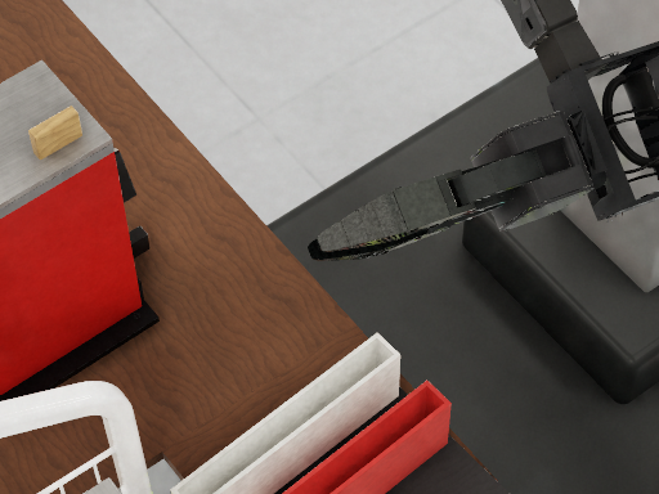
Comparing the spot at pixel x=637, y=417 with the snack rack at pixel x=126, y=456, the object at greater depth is the spot at pixel x=637, y=417.
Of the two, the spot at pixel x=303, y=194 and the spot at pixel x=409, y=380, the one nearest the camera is the spot at pixel x=409, y=380.
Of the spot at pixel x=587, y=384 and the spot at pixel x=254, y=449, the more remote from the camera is the spot at pixel x=587, y=384.
